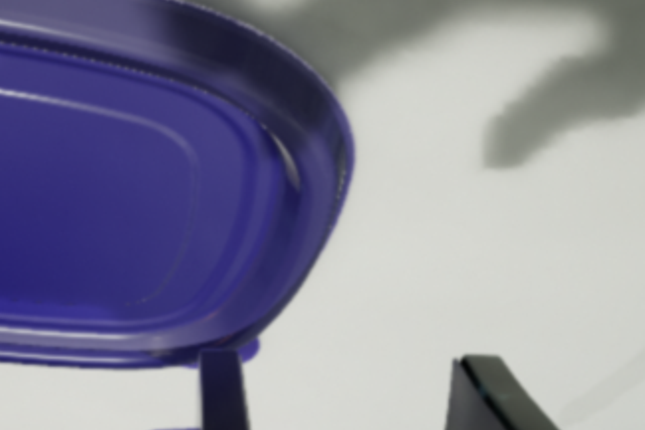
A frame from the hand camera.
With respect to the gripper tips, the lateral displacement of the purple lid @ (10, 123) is 66 mm to the left.
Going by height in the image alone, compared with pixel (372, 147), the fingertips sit lower.
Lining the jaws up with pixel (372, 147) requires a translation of 13 mm to the right and 37 mm up.
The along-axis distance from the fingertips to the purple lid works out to 48 mm.
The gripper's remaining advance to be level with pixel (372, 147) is 50 mm.
